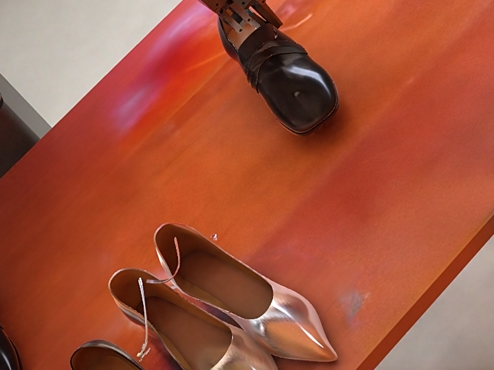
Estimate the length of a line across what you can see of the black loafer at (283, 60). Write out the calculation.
True size ≈ 9.4 cm
Edges: (251, 85), (302, 46)
Apparent size = sqrt((302 - 251)^2 + (85 - 46)^2) = 64 px
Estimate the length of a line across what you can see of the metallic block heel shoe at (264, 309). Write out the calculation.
True size ≈ 26.6 cm
Edges: (155, 247), (333, 349)
Apparent size = sqrt((333 - 155)^2 + (349 - 247)^2) = 205 px
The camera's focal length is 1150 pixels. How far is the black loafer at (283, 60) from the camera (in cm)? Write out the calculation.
Depth = focal length * true size / apparent size = 1150 * 9.4 / 64 = 168.9 cm
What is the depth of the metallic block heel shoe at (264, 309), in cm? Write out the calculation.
Depth = focal length * true size / apparent size = 1150 * 26.6 / 205 = 149.2 cm
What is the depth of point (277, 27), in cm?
165.5
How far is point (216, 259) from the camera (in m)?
1.476
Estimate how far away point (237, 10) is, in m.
1.572
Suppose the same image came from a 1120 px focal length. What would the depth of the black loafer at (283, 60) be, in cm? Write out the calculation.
Depth = focal length * true size / apparent size = 1120 * 9.4 / 64 = 164.5 cm
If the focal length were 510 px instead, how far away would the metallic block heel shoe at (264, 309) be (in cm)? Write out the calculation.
Depth = focal length * true size / apparent size = 510 * 26.6 / 205 = 66.2 cm
